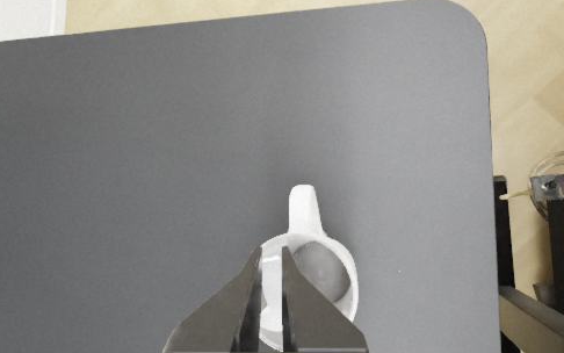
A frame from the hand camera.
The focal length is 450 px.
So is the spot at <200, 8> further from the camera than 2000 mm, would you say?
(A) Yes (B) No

(B)

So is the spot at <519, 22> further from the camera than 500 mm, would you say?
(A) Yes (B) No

(A)

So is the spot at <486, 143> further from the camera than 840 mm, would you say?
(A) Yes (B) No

(B)

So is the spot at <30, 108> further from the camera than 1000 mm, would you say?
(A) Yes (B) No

(B)

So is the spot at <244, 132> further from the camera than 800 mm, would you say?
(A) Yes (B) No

(B)

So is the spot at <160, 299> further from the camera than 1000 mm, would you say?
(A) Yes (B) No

(B)

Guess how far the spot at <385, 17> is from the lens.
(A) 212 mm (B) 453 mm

(B)

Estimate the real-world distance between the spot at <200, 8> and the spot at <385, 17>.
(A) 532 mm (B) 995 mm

(B)

